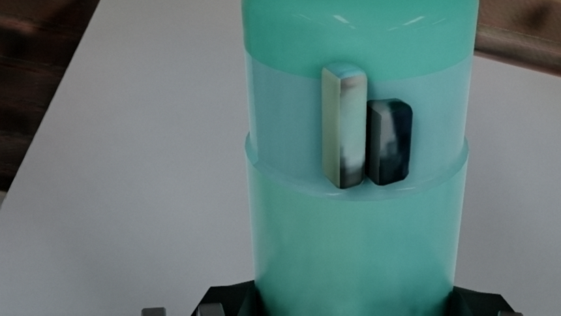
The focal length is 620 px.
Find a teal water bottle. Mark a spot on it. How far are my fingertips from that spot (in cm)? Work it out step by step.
Where the fingertips would meet: at (350, 288), depth ≈ 22.5 cm
Teal water bottle: at (391, 196), depth ≈ 15.4 cm
Ahead = object depth − fingertip depth = 15.4 − 22.5 = -7.1 cm
Right of the fingertips ≈ 0.4 cm
Down from the fingertips ≈ -4.1 cm
Distance = √(ahead² + right² + down²) = √((-7.1)² + 0.4² + (-4.1)²) = 8.2 cm
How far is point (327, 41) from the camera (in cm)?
13.8
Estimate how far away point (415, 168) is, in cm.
15.4
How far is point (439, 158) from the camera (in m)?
0.158
